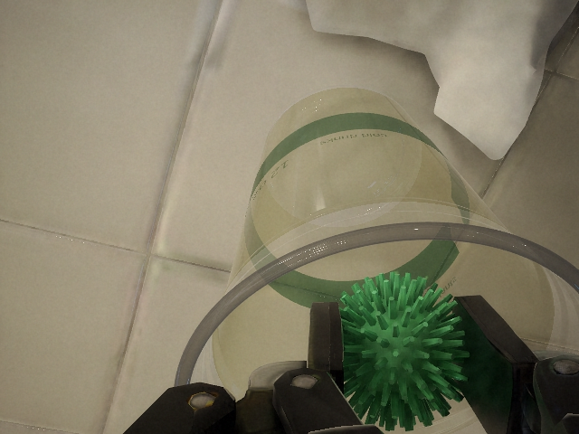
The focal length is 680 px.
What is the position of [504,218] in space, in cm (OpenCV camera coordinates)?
(8.1, 0.1, 25.6)

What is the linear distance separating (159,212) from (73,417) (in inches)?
4.71

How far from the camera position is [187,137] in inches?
9.10

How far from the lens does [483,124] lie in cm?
20.2

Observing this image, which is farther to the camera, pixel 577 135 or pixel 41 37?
pixel 577 135

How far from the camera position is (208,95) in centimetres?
22.2

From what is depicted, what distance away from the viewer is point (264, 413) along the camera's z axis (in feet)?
0.400

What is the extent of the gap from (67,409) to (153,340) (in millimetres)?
59

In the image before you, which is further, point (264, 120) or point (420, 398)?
point (264, 120)

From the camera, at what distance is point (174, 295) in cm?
27.0

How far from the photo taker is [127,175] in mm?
238

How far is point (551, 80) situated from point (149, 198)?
143 millimetres

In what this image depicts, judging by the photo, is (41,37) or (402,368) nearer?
(402,368)

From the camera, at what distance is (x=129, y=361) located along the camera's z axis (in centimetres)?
29.0

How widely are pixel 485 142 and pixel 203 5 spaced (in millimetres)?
94

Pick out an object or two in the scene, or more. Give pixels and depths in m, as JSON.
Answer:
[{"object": "green spiky ball", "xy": [377, 328], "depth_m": 0.158}]

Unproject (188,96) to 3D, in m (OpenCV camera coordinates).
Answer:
(-0.033, -0.040, 0.223)

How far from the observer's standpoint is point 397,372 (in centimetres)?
15.3
